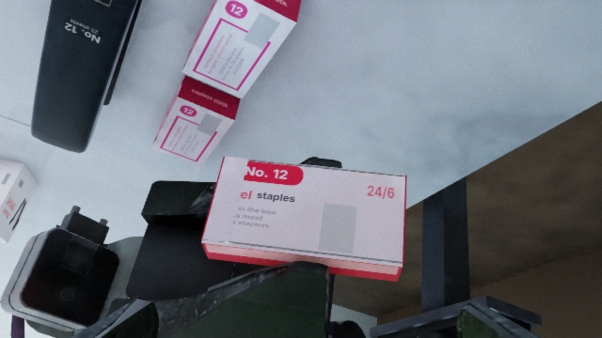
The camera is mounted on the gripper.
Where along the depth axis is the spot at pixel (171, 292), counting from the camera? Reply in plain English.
Depth: 24.4 centimeters.
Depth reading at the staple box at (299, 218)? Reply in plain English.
Depth: 17.3 centimeters.
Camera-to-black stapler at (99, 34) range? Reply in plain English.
It's about 22.3 centimeters away.
